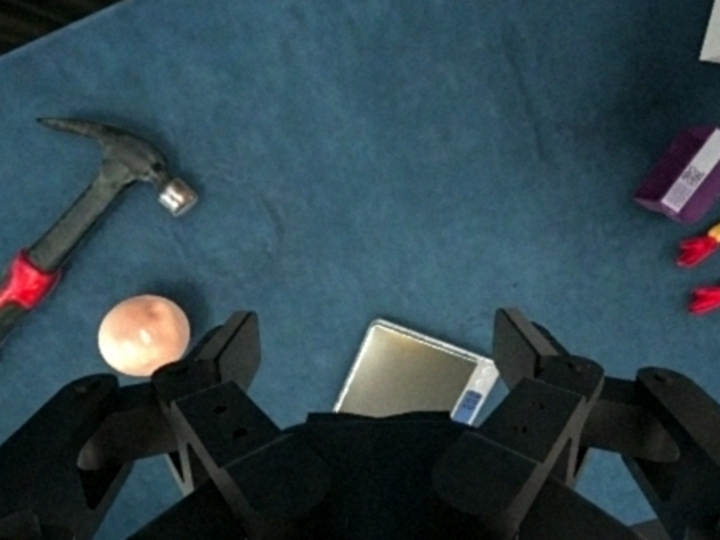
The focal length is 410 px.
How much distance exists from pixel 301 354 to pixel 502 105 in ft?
0.850

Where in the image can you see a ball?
[134,338]

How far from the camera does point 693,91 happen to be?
11.40 inches

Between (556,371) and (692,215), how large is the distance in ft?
0.923

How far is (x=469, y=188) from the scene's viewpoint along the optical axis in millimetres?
316

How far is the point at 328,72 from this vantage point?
29.6 cm

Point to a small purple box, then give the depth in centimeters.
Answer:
[712, 155], 27.3 centimeters

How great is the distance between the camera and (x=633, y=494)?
0.396 meters

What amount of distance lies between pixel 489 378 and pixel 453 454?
1.023 feet

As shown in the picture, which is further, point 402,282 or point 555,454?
point 402,282

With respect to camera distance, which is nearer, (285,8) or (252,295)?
(285,8)

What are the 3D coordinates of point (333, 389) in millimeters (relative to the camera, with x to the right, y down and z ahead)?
(-21, 109, 371)

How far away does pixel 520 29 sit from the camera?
283mm

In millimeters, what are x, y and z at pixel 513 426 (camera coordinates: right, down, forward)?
(28, 28, 72)

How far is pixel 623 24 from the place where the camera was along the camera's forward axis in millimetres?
279

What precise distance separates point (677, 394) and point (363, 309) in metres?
0.268

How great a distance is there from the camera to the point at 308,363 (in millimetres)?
364

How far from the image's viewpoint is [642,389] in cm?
9.3

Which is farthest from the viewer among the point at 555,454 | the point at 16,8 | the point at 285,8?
the point at 16,8
